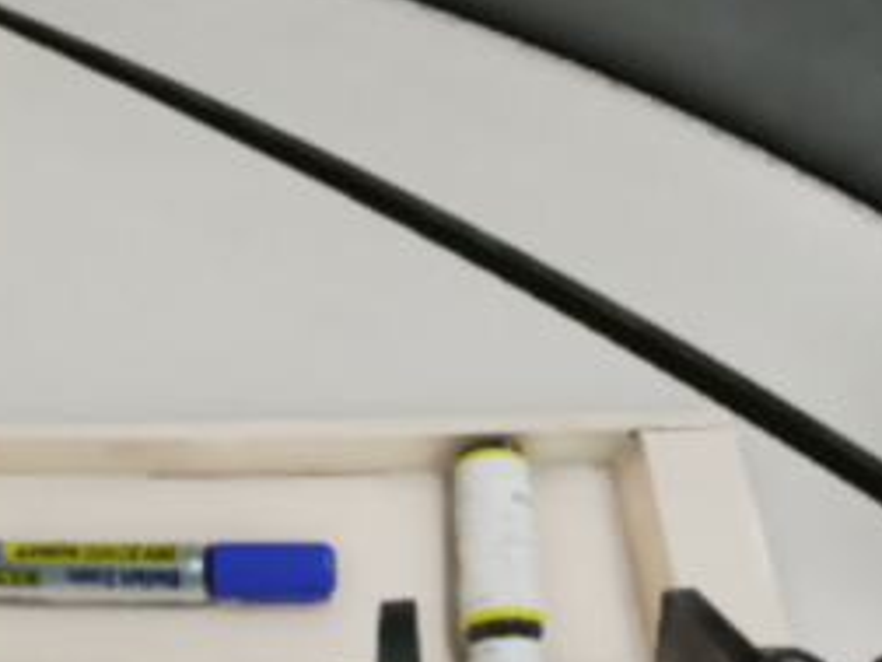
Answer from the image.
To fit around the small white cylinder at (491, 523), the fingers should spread 2.3cm.
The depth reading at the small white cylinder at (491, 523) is 23.7cm.
